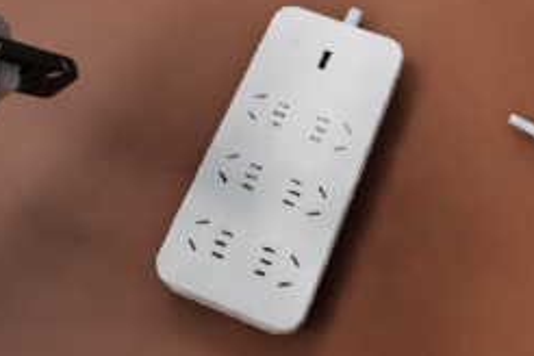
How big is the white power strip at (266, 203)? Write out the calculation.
True span ≈ 19.9 cm
Edge pixels: (221, 311), (347, 13)
Span in the image = sqrt((347 - 221)^2 + (311 - 13)^2) = 324 px
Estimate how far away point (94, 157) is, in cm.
38.6
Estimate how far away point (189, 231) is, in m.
0.344
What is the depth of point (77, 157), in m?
0.386
